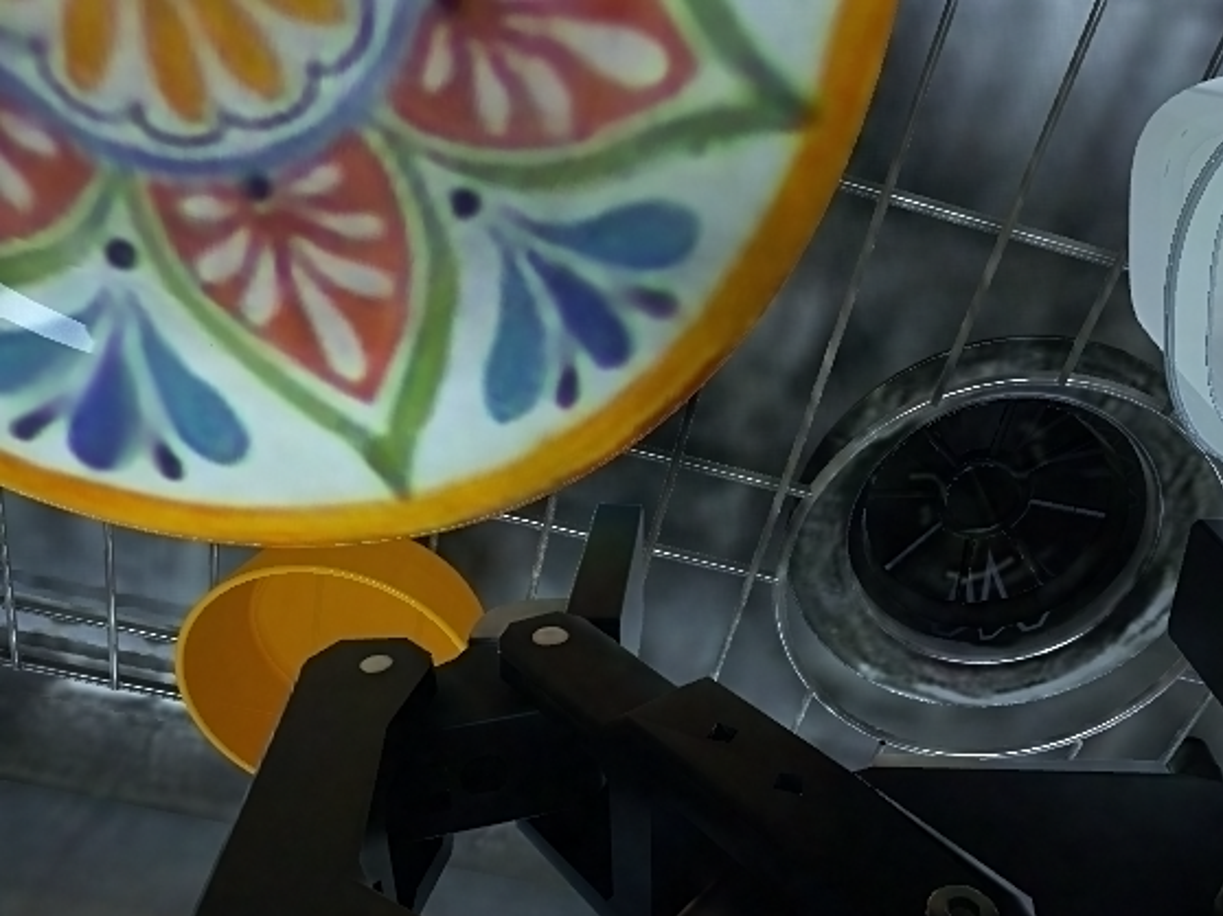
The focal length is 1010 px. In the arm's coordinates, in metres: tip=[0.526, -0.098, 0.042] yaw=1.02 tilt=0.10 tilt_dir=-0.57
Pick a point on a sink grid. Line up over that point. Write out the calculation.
Sink grid: pixel (1116, 266)
Going straight down, the gripper lands at: (841, 331)
Offset right in the picture: about 0.054 m
Offset up in the picture: about 0.027 m
Picture right, in the arm's axes = (cos(yaw), sin(yaw)) = (cos(1.02), sin(1.02)) = (0.523, 0.852)
Picture up, in the arm's axes = (-sin(yaw), cos(yaw)) = (-0.852, 0.523)
Move = offset right * picture right + offset up * picture up = 0.054 * (0.523, 0.852) + 0.027 * (-0.852, 0.523) = (0.005, 0.060) m
New position = tip + move = (0.526, -0.098) + (0.005, 0.060) = (0.531, -0.038) m
Distance to move = sqrt(0.005^2 + 0.060^2) = 0.060 m
Lined up before moving (within 0.02 m)? 0.060 >= 0.02, so no
